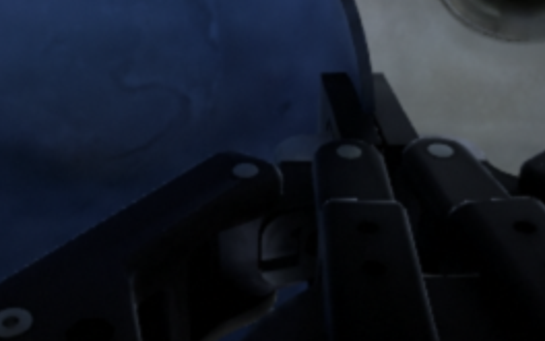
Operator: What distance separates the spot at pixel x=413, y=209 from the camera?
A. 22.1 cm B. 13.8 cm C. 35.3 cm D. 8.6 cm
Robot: B. 13.8 cm
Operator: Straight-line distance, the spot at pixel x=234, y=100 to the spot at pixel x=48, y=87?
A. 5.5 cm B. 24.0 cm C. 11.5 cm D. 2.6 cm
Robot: A. 5.5 cm
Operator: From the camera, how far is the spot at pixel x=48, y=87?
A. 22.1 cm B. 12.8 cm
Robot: A. 22.1 cm
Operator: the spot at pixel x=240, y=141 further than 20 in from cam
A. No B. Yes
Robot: A. No
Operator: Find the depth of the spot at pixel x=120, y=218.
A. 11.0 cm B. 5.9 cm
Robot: A. 11.0 cm
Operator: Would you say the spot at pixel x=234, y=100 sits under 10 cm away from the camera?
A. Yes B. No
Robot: B. No
